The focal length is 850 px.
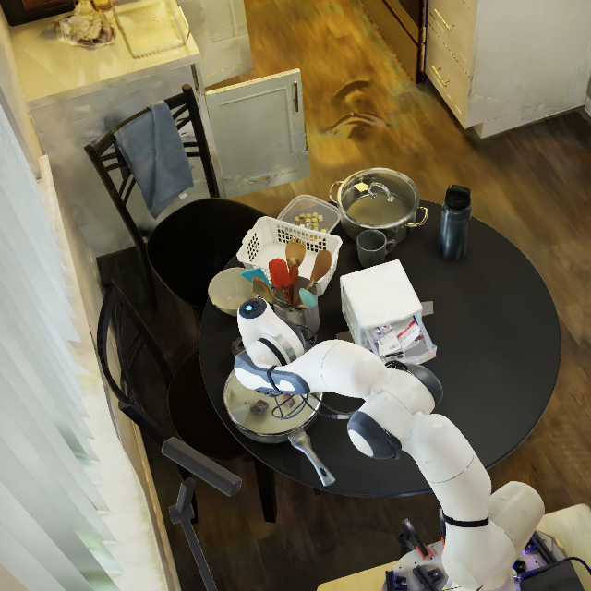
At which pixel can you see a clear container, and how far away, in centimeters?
(291, 211), 275.1 centimeters

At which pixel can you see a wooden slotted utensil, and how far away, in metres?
(298, 254), 2.406 metres

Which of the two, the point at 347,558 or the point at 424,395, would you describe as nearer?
the point at 424,395

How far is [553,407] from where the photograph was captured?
3135 millimetres

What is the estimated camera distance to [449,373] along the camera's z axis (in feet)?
7.82

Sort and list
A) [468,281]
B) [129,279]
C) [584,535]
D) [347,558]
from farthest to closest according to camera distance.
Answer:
[129,279]
[347,558]
[468,281]
[584,535]

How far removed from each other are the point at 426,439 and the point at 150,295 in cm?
204.3

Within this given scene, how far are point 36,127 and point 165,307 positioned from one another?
2.944 feet

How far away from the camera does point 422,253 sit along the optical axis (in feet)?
8.68

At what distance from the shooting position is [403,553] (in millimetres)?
2275

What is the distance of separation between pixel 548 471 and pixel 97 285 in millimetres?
1921

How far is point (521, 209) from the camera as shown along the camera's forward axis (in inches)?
146.54

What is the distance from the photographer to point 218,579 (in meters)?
2.85

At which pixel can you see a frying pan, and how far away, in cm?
(300, 440), 222.1 cm

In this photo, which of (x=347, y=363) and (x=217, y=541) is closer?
(x=347, y=363)

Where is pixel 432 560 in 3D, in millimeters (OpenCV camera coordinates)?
(338, 652, 2084)

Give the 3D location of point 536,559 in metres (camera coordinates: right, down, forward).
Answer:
(0.589, 0.643, 2.063)

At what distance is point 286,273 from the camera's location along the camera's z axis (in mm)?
2412

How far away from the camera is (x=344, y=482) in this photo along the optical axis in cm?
221.3

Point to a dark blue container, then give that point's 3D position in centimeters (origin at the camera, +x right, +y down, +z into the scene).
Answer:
(457, 238), at (48.6, -17.0, 253.4)

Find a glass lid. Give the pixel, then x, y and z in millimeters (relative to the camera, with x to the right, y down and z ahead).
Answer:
(365, 201), at (216, -290, 2618)

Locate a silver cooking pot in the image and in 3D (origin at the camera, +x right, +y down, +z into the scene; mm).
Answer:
[400,229], at (324, -204, 2618)

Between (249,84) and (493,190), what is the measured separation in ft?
4.04
